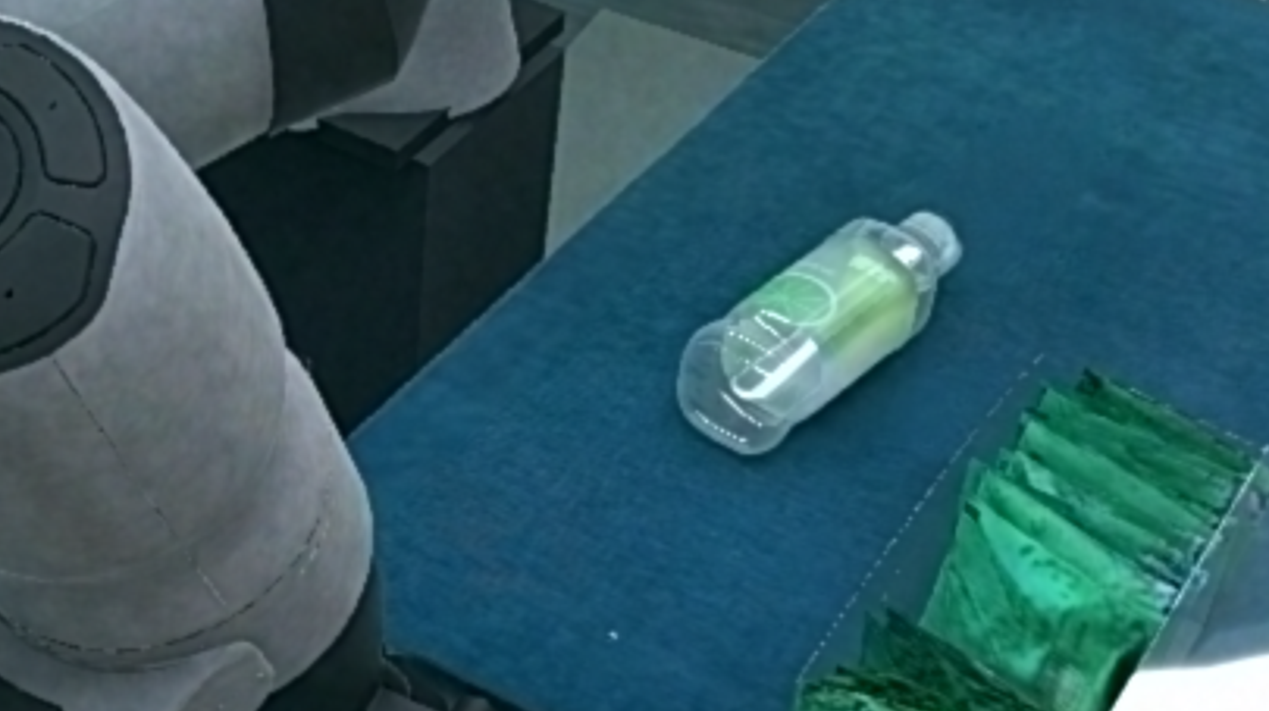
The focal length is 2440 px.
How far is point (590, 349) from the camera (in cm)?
113.9
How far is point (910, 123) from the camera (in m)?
1.334
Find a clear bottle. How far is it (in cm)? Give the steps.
Pixel: (734, 399)
Edge pixels: (768, 283), (847, 385)
Apparent size = √((847 − 768)² + (385 − 283)²) = 129 px
Actual size ≈ 5.9 cm
Distance from the camera = focal length × actual size / apparent size = 2440 × 5.9 / 129 = 111.6 cm
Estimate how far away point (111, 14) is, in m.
0.518
